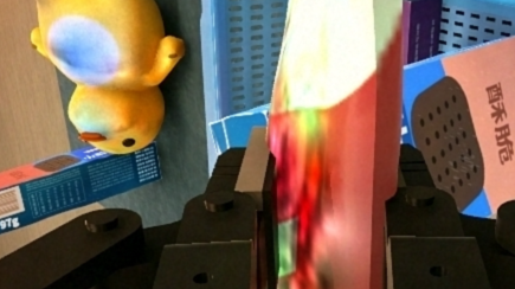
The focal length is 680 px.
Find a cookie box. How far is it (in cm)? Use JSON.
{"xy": [63, 174], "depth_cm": 74.2}
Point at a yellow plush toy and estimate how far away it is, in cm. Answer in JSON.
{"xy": [120, 65], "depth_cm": 66.6}
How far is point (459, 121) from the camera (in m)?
0.375
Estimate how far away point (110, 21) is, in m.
0.652
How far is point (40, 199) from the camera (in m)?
0.731
